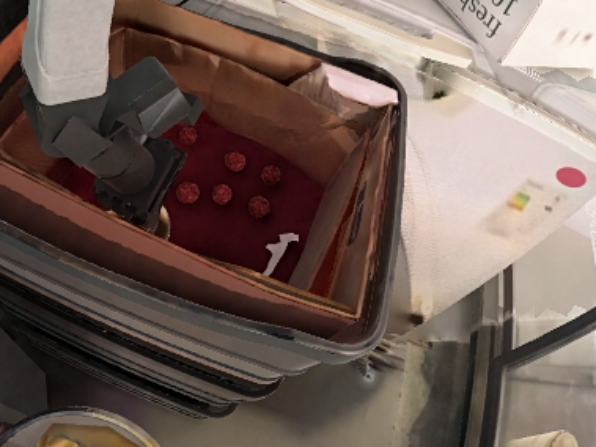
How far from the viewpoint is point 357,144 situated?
59.7cm

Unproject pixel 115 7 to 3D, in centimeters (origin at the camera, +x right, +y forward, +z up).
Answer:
(-24.5, 53.7, 29.8)

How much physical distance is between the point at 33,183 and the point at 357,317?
1.044 feet

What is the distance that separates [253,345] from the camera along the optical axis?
445 mm

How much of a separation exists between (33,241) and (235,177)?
1.100ft

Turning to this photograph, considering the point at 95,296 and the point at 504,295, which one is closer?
the point at 95,296

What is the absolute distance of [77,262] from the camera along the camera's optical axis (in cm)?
36.3

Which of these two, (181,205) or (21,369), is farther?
(21,369)

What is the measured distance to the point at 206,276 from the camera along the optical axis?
1.301 ft

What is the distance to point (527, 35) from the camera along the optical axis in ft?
1.66

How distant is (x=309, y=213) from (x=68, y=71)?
17.09 inches

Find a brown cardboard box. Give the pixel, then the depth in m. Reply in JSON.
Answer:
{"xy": [343, 114], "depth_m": 0.577}

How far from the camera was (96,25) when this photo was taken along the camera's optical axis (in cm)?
26.2

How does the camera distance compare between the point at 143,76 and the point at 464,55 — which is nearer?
the point at 143,76

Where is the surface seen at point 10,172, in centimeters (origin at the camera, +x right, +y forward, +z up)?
(-26.6, 35.9, 4.3)

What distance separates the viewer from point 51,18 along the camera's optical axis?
234mm

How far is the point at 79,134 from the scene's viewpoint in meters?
0.32

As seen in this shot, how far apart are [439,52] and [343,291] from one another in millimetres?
336
